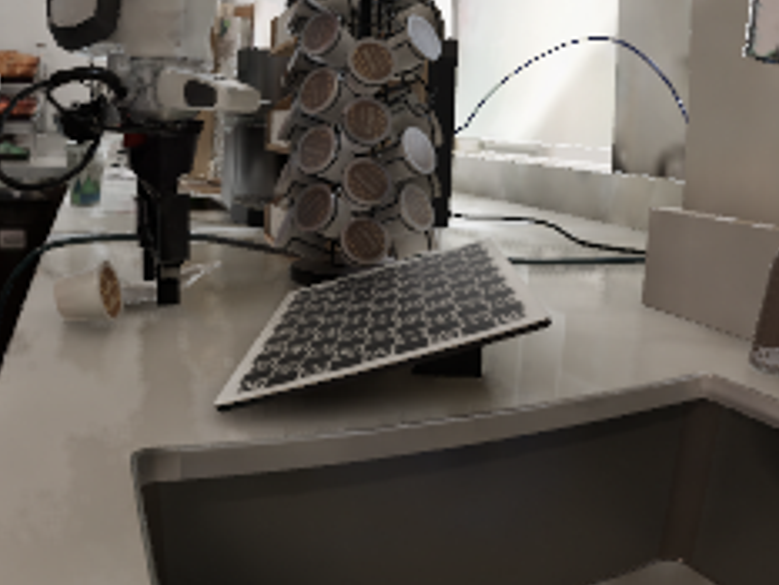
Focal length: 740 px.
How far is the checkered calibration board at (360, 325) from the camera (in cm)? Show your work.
Actual size ≈ 20.0 cm
Opposite edges: (244, 358), (524, 281)
Apparent size = √((524 - 244)² + (358 - 281)²) = 290 px
Depth = focal length × actual size / apparent size = 740 × 20.0 / 290 = 51.0 cm
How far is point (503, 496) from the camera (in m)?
0.457
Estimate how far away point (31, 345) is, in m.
0.500
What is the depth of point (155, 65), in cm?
60.7
